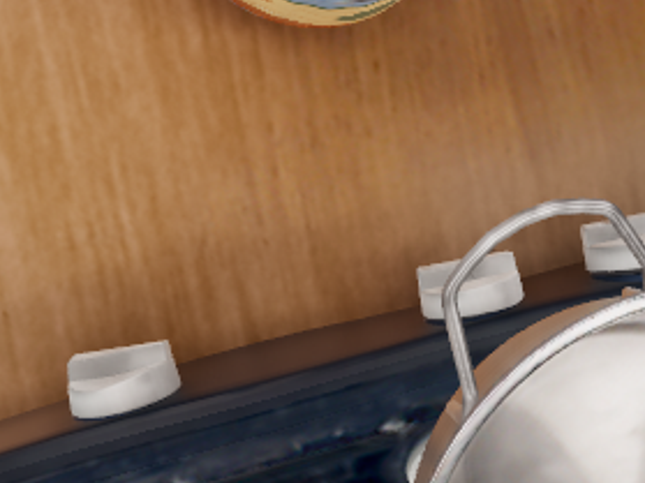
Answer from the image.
Q: Can you tell if point column 324, row 373 is more than 40 cm away from the camera?
A: No.
Q: How far is it from point column 324, row 373 over to point column 253, row 481? Measure in cm.
A: 3.0 cm.
Q: How far is point column 498, row 394 located from point column 604, row 481? Measure in cm.
A: 5.1 cm.
Q: Find the distance between point column 616, row 213 and the camera. Measure in cm.
A: 13.9 cm.
Q: Which is closer to where the photo was taken from, point column 498, row 394 or point column 604, row 481?
A: Point column 498, row 394.
Q: So how far away from us is point column 253, row 481 in this picture? Measure in cm.
A: 21.8 cm.
Q: Distance of point column 616, row 213 relative to point column 149, row 400? Measure in cm.
A: 12.6 cm.
Q: From where this photo was taken, how far away is point column 421, row 329? Measure in cm.
A: 23.4 cm.
